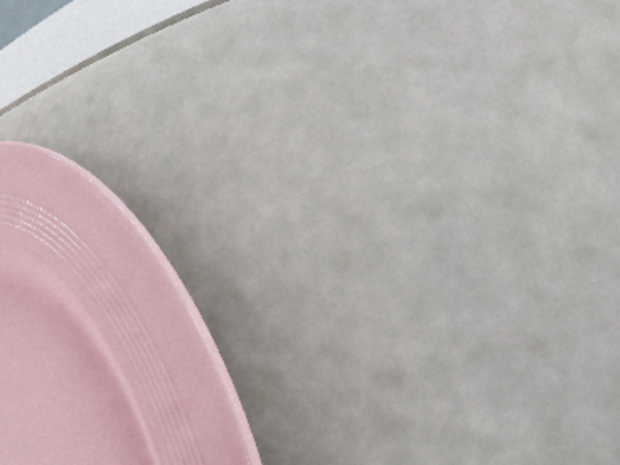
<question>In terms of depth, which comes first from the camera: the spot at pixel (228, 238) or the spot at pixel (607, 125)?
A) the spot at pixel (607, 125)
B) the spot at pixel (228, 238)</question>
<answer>A) the spot at pixel (607, 125)</answer>
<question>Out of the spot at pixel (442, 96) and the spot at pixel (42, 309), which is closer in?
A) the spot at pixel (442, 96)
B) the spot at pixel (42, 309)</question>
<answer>A) the spot at pixel (442, 96)</answer>
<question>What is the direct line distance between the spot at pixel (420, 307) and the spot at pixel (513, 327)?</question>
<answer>1.6 cm.</answer>
